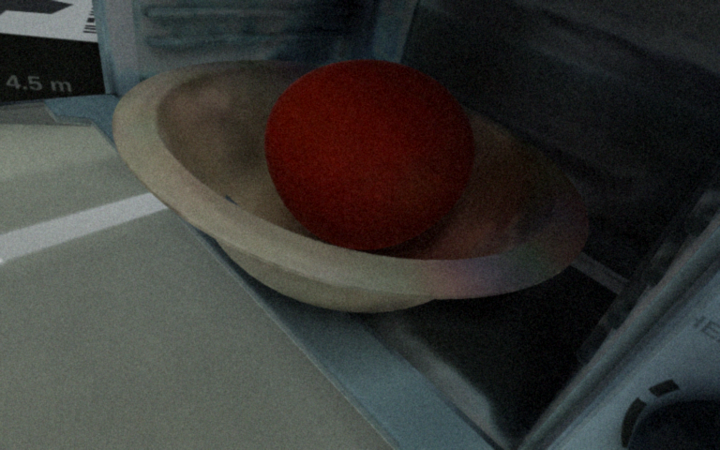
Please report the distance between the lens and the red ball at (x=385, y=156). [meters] 0.13m
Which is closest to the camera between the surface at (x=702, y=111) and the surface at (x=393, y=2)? the surface at (x=702, y=111)
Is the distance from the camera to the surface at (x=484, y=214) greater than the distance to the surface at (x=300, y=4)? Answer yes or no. no
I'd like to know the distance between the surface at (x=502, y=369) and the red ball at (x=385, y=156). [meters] 0.08m
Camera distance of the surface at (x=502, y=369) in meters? 0.15m
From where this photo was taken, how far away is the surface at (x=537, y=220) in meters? 0.15m
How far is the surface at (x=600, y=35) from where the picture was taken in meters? 0.22m
